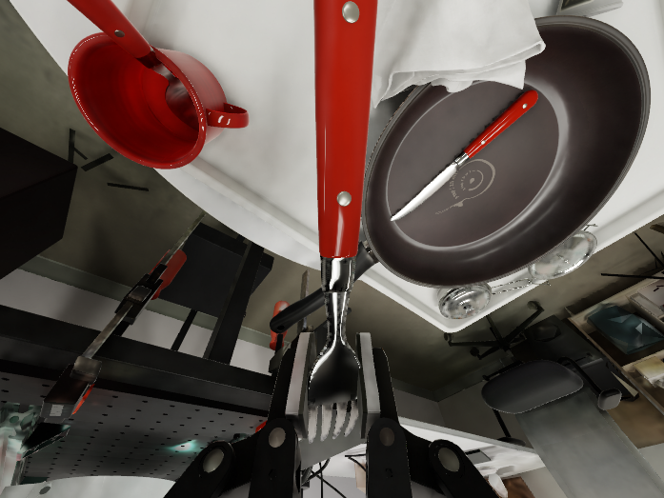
Which one is closer to the lens, the fork at (338, 127) or the knife at (485, 137), in this image? Answer: The fork is nearer the lens.
need distance the fork at (338, 127) to the red handled utensil at (121, 28)
No need to be exact. Answer: Around 17cm.
Give the 3D distance separating the surface at (101, 130) and the surface at (658, 50). No need to be exact. Answer: The distance is about 55cm.
For the red handled utensil at (121, 28) and the surface at (95, 239), whose distance to the camera is larger? Answer: I'd go with the surface at (95, 239).
